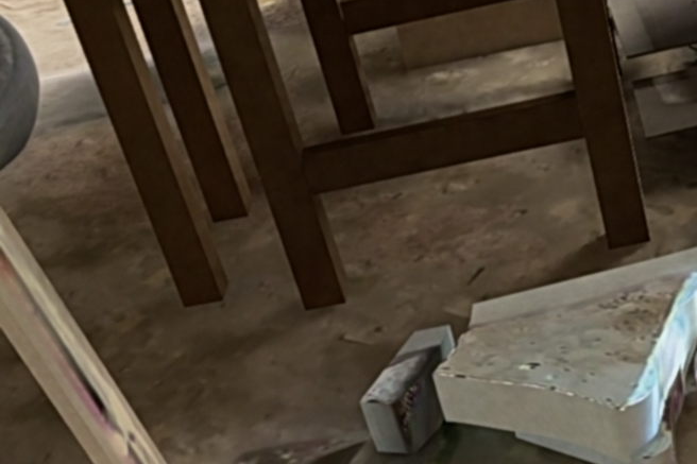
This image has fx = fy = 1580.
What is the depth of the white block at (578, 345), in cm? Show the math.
Real span ≈ 17.6 cm
Opposite edges: (469, 324), (687, 367)
Apparent span = √((687 - 469)² + (367 - 324)²) = 222 px
Depth = focal length × real span / apparent span = 1580 × 17.6 / 222 = 125.3 cm
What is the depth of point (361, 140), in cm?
142.6
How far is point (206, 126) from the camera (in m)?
1.657
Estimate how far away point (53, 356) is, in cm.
108.8
